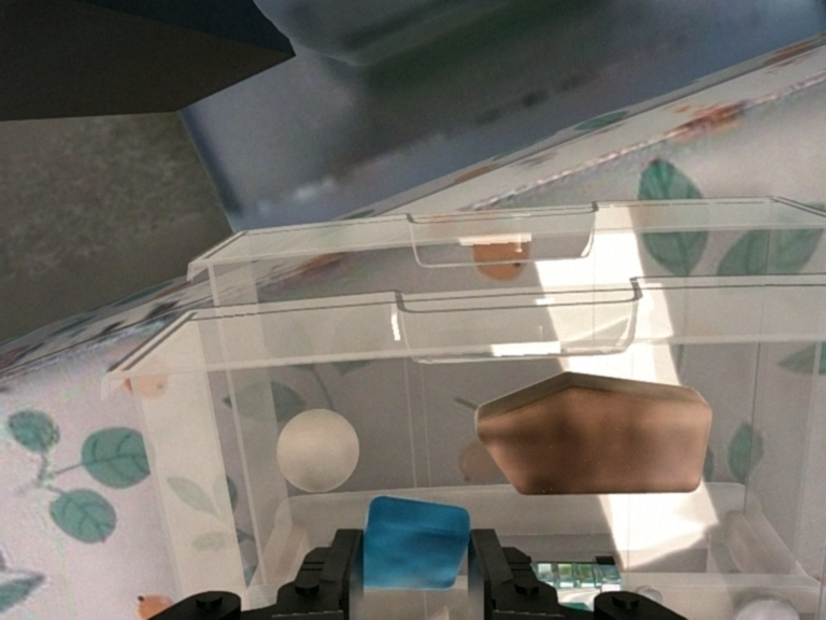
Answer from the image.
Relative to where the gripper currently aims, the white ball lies 1.2 inches to the left and 1.0 inches up.
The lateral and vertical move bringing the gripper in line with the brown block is 2.4 inches to the right and 1.5 inches up.
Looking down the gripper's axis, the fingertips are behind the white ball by 0.9 inches.
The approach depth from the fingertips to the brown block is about 0.9 inches.
